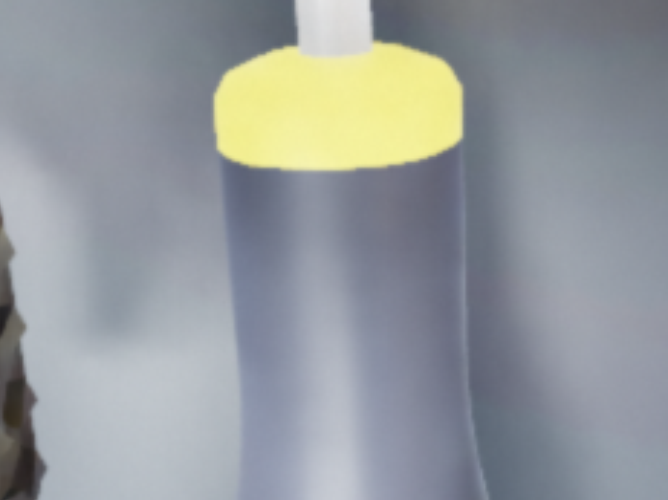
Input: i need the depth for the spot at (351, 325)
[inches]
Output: around 2.6 inches
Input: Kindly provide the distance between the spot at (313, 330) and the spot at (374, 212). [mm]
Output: around 8 millimeters
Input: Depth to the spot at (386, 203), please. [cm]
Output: around 6.5 centimeters
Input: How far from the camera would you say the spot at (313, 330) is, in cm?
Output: around 6.7 centimeters
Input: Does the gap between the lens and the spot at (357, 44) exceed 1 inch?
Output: yep
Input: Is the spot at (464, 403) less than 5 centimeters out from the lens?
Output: nope
